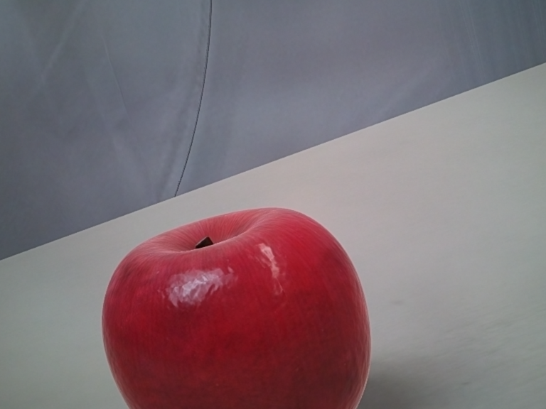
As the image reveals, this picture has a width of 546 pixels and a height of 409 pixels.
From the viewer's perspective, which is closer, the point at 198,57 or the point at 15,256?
the point at 15,256

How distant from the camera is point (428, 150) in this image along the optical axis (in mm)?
916

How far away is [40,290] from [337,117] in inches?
11.20

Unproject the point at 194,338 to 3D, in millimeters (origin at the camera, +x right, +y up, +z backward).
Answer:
(-22, -38, -564)

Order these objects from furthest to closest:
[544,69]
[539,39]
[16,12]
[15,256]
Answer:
[539,39]
[544,69]
[16,12]
[15,256]

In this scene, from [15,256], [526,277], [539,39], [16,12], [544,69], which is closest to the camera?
[526,277]

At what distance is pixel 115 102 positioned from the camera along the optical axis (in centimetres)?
99.1

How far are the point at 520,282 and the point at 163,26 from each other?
1.134 ft

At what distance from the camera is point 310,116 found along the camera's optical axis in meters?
1.054

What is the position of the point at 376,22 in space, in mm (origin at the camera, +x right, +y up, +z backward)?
(56, 99, -1070)

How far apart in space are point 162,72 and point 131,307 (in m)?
0.438

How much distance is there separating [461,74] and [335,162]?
0.199m

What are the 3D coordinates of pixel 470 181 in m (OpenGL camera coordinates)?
(0.085, 0.010, -0.850)

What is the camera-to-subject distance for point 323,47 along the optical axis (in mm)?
1054

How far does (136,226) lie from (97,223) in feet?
0.345

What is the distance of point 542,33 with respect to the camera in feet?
3.718

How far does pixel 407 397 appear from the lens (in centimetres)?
62.6

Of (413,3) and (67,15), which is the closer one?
(67,15)

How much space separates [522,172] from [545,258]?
0.123 metres

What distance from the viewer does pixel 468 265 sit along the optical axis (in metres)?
0.741

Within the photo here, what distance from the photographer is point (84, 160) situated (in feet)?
3.232

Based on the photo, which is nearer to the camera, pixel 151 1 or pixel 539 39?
pixel 151 1

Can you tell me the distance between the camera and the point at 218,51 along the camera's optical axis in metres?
1.019
